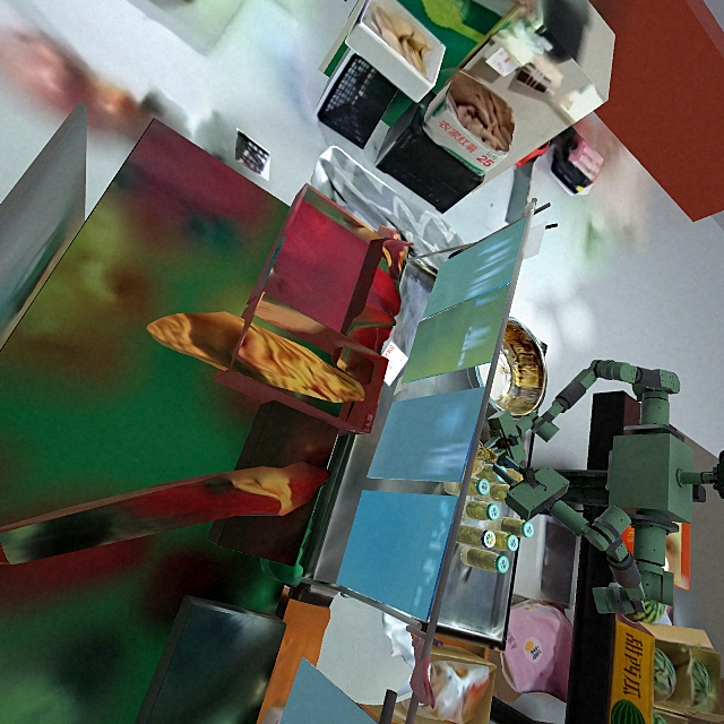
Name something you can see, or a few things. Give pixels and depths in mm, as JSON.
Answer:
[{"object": "black plastic crate", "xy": [433, 178], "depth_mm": 2677}, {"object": "filled jar", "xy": [479, 559], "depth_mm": 1479}]

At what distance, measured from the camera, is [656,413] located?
66.56 inches

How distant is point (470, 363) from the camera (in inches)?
42.23

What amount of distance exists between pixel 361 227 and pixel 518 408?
35.96 inches

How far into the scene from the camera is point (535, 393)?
1.791m

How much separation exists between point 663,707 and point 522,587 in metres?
0.792

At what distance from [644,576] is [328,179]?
1851mm

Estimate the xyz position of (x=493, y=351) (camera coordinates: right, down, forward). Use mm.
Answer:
(301, -24, 1023)

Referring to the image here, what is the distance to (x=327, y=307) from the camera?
1.448m

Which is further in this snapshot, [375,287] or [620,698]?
[620,698]

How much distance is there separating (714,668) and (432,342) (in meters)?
1.986

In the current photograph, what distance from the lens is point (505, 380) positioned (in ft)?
6.029

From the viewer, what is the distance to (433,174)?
265.6 centimetres

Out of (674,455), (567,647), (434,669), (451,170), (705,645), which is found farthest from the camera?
(451,170)

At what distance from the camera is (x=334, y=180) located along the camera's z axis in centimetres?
186.0

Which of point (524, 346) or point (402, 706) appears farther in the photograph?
point (524, 346)

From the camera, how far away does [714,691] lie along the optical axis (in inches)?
73.90

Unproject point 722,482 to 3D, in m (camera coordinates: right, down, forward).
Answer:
(1.135, 0.380, 1.414)
